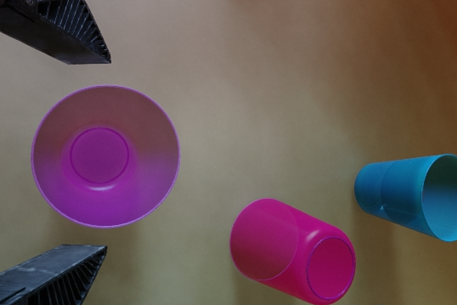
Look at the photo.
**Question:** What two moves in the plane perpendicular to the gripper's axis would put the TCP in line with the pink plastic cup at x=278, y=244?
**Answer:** Right: 10.7 cm and down: 6.8 cm

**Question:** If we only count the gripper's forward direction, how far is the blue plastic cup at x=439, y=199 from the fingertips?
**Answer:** 17.5 cm

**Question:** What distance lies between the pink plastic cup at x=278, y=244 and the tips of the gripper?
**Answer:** 14.1 cm

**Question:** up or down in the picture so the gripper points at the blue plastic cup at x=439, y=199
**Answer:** Down

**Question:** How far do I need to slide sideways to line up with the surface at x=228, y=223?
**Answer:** Right: 6.4 cm

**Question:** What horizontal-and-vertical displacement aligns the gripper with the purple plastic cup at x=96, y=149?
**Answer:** Left: 3.3 cm and up: 0.4 cm

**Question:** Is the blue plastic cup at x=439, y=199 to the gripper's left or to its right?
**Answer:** Right

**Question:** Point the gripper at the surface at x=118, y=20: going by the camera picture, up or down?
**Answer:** Up

